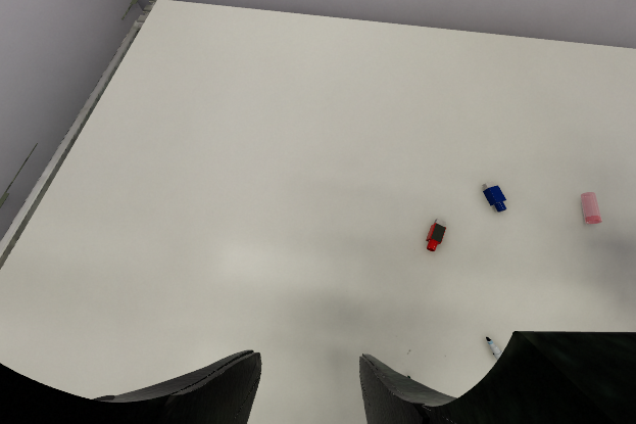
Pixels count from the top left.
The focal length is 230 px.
Please estimate how far the point at (397, 228) lies ahead of the gripper tips along its pointing axis. Give it in centimetres. Format: JSON
Answer:
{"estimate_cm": 17.2}
Under 30 cm from my fingertips to the point at (309, 68)? Format: JSON
Answer:
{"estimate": false}
What would it take, sideways and vertically, for the arm to point at the point at (328, 198)? Give it in centimetres. Format: JSON Positive means right and down.
Answer:
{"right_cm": 1.5, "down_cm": -2.5}
Please tell me the depth of the clear pink pen cap located at (588, 205) as seen from the camera. Give it in centimetres. Format: JSON
Answer:
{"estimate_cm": 28.4}
Ignoring left-right and up-down, how far ahead of the fingers along the tool axis is the point at (328, 198)? Give it in centimetres. Format: JSON
Answer:
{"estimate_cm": 19.6}
Tell me the horizontal and vertical moves to align the end effector with the clear pink pen cap located at (588, 205). Give it in centimetres. Format: JSON Count right and down as positive.
Answer:
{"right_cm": 34.0, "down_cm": -1.9}
I'm aiming for the point at (397, 228): left or right from here? Format: JSON
Answer:
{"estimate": "right"}
